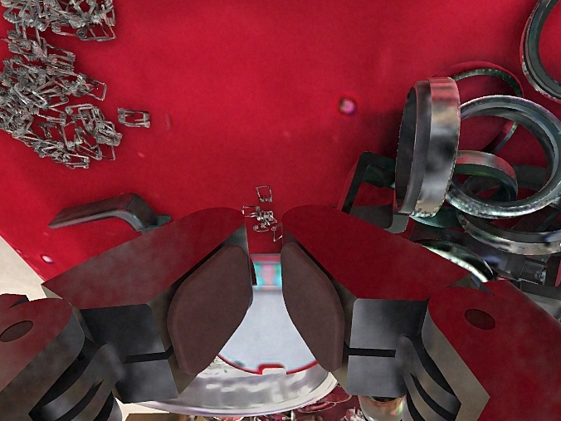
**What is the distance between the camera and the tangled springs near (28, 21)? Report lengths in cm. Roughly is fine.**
The depth is 15 cm.

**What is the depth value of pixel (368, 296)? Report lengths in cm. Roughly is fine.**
Roughly 6 cm.

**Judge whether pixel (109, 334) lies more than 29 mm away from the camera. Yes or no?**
Yes

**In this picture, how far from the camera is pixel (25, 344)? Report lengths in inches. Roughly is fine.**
About 2 in.

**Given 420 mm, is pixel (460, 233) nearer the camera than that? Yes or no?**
Yes

